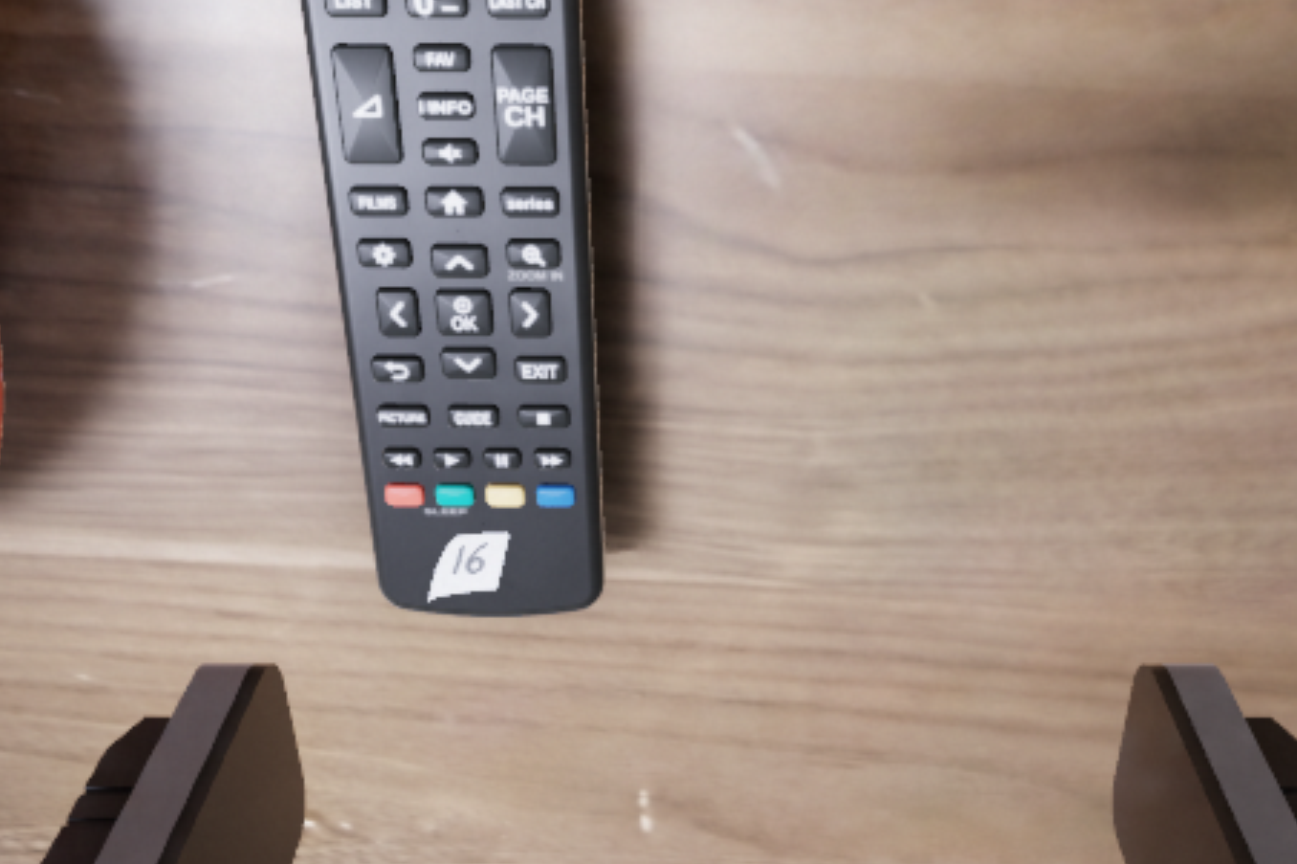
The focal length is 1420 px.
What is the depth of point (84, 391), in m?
0.281
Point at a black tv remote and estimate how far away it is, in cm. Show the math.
Position in the image: (497, 394)
Endpoints: (336, 255), (590, 245)
Size in the image = sqrt((590 - 336)^2 + (255 - 245)^2) = 254 px
Actual size ≈ 4.4 cm
Distance = focal length * actual size / size in the image = 1420 * 4.4 / 254 = 24.6 cm
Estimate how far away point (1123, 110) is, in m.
0.251
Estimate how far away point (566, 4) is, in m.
0.224
